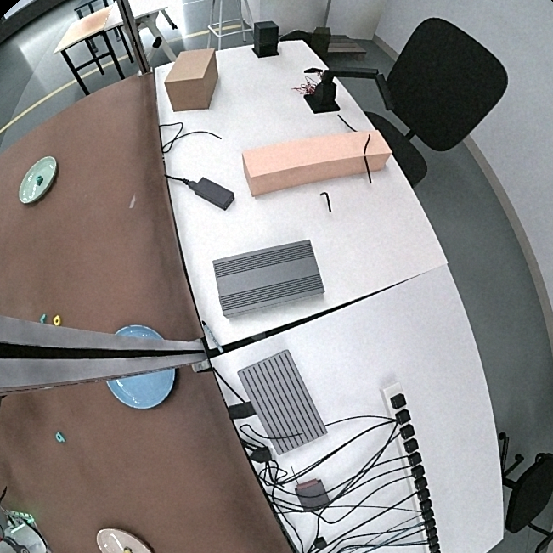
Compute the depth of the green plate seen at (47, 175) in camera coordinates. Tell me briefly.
Around 70.7 cm.
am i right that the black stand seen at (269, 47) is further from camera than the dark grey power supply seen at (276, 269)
yes
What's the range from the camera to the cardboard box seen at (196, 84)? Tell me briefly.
Maybe 68.2 cm.
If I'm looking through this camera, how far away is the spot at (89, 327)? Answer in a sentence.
That's 59.3 cm.
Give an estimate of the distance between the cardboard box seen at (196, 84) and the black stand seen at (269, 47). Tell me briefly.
Best guess: 45.3 cm.
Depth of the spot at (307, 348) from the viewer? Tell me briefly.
61.2 cm.
